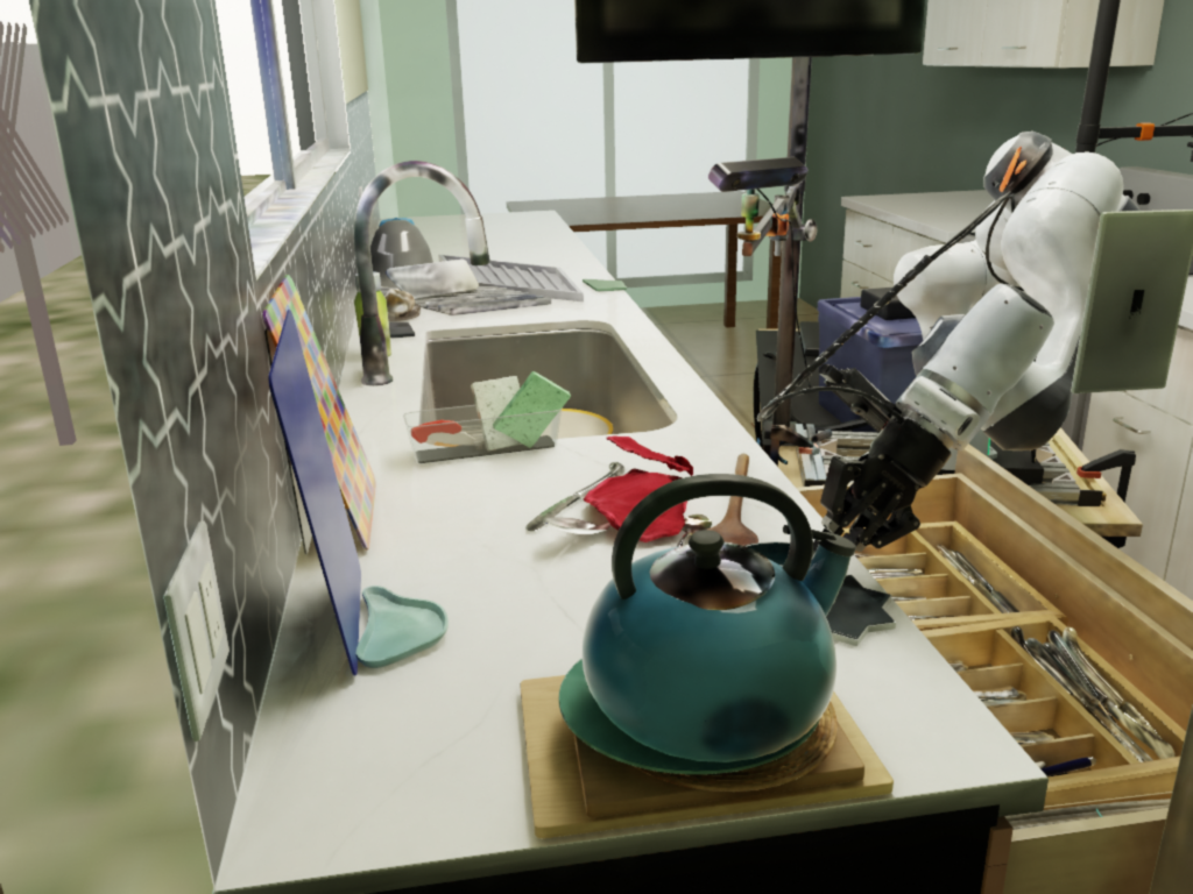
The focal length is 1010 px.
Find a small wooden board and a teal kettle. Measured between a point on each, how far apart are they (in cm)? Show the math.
Small wooden board: pixel (620, 788), depth ≈ 78.0 cm
Teal kettle: pixel (717, 669), depth ≈ 74.2 cm
Difference in the image plane ≈ 12.2 cm
Depth difference = 78.0 - 74.2 = 3.8 cm
Total distance = sqrt(difference in the image plane^2 + depth difference^2) = sqrt(12.2^2 + 3.8^2) = 12.8 cm
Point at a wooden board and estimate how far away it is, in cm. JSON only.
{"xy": [538, 708], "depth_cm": 90.1}
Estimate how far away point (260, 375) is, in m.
1.071
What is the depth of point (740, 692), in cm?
74.0
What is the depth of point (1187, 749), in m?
0.824
